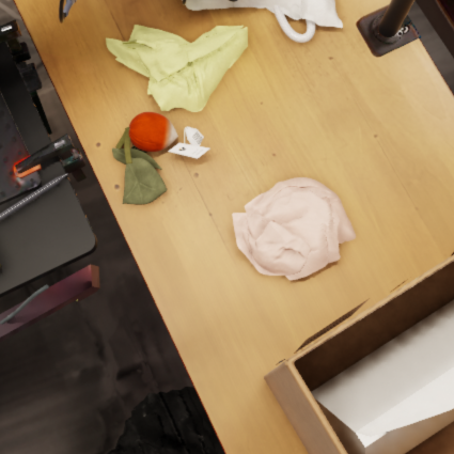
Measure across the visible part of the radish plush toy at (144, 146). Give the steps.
Physical span ≈ 15.1 cm
Endpoints: (133, 204), (151, 112)
Apparent span = sqrt((151 - 133)^2 + (204 - 112)^2) = 94 px
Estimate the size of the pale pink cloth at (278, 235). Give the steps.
Physical span ≈ 18.0 cm
Endpoints: (243, 253), (341, 204)
Apparent span = sqrt((341 - 243)^2 + (253 - 204)^2) = 110 px
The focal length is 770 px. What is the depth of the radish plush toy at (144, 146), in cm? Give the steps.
Depth = focal length * physical span / apparent span = 770 * 15.1 / 94 = 123.7 cm
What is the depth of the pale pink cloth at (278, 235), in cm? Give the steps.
Depth = focal length * physical span / apparent span = 770 * 18.0 / 110 = 126.0 cm
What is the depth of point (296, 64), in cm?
130.9
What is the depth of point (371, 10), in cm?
132.5
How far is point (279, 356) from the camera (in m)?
1.207
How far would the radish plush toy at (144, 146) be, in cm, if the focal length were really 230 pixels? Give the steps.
Depth = focal length * physical span / apparent span = 230 * 15.1 / 94 = 36.9 cm
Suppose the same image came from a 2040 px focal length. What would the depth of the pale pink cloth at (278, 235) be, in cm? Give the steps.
Depth = focal length * physical span / apparent span = 2040 * 18.0 / 110 = 333.8 cm
